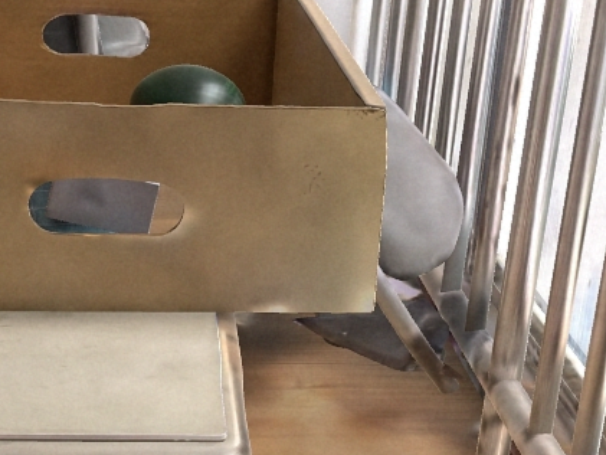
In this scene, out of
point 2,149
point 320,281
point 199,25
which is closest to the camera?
point 2,149

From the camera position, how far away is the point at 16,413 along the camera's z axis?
0.624 metres

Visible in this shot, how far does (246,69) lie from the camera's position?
1049 mm

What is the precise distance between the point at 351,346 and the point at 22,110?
0.885 metres

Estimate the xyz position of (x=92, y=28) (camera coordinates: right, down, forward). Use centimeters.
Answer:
(-18.2, -17.3, 127.2)

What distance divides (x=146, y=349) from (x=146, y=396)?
0.048m

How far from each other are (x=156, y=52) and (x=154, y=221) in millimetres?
229

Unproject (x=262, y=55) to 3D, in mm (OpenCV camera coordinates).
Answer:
(-29, -123, 1046)

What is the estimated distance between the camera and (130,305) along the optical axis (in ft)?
2.390

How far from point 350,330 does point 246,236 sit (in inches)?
32.85

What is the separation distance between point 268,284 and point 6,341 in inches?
5.24

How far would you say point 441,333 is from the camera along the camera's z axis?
1.529 metres

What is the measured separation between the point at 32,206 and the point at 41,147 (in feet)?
0.409

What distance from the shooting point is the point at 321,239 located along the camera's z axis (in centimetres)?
73.0

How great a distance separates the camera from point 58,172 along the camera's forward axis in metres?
0.698

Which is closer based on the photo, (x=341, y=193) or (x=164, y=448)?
(x=164, y=448)

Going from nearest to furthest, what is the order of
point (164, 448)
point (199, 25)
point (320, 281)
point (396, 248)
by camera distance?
1. point (164, 448)
2. point (320, 281)
3. point (199, 25)
4. point (396, 248)

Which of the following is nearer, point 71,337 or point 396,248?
point 71,337

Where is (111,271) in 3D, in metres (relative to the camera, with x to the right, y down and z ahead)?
(-0.094, 0.022, 0.720)

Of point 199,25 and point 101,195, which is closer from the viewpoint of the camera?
point 101,195

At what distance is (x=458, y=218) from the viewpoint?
149.9 cm

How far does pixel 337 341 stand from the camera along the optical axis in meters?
1.542

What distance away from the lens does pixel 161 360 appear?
681mm
